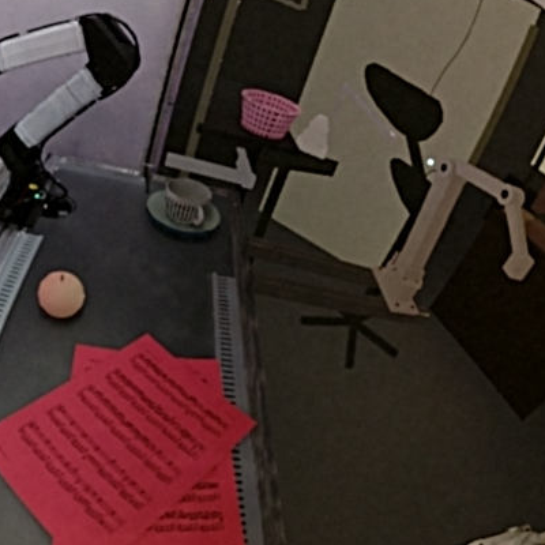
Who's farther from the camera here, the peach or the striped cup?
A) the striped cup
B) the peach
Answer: A) the striped cup
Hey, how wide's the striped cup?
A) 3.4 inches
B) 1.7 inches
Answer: A) 3.4 inches
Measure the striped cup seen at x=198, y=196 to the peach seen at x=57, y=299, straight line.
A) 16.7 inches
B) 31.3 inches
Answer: A) 16.7 inches
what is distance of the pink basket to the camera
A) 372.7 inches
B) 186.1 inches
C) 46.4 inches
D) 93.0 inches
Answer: C) 46.4 inches
